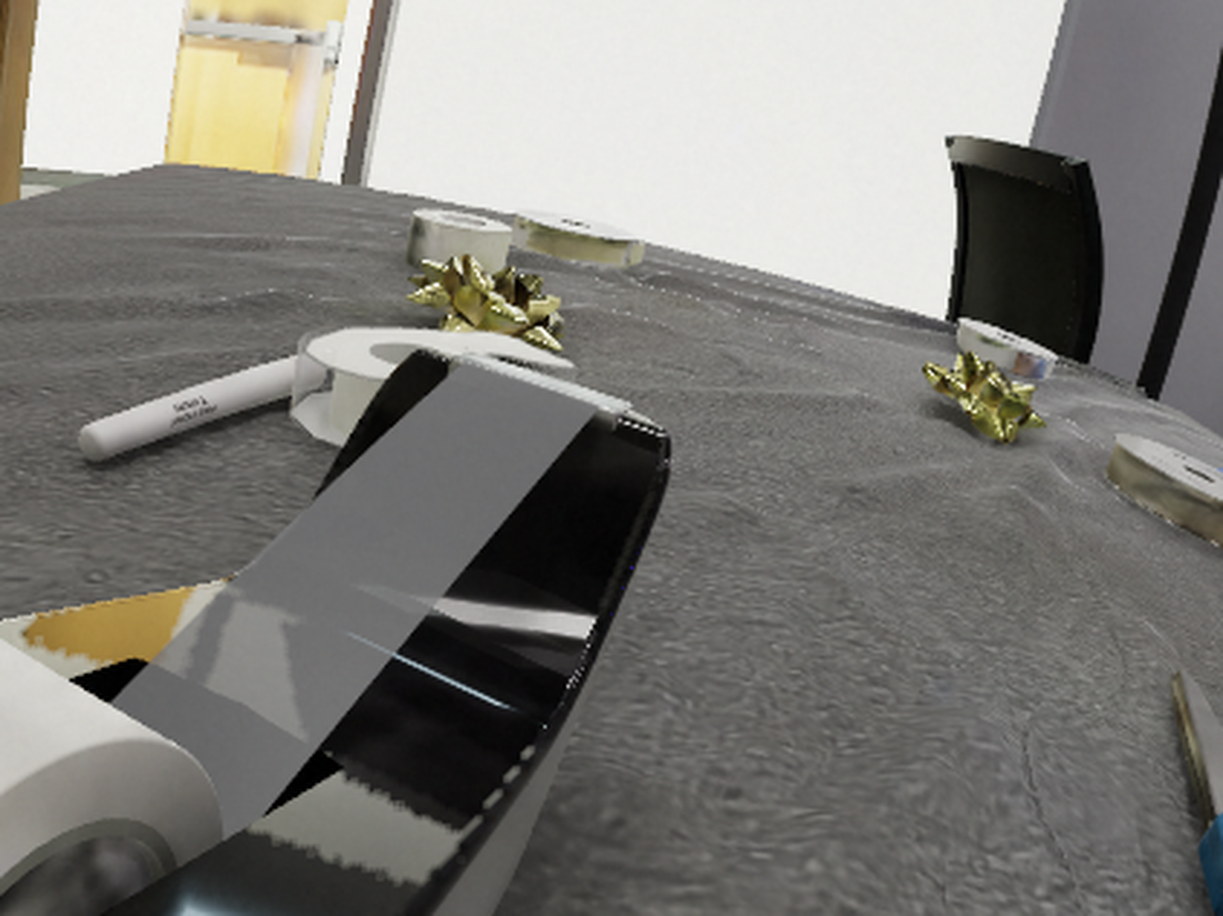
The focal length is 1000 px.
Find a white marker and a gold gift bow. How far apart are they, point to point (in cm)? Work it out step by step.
White marker: at (203, 400), depth ≈ 25.5 cm
Gold gift bow: at (524, 307), depth ≈ 39.9 cm
Offset across the image ≈ 11.1 cm
Depth offset = 39.9 − 25.5 = 14.4 cm
Total distance = √(offset across the image² + depth offset²) = √(11.1² + 14.4²) = 18.2 cm
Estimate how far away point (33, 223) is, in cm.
47.0
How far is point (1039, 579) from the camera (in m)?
0.293
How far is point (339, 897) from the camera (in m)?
0.068
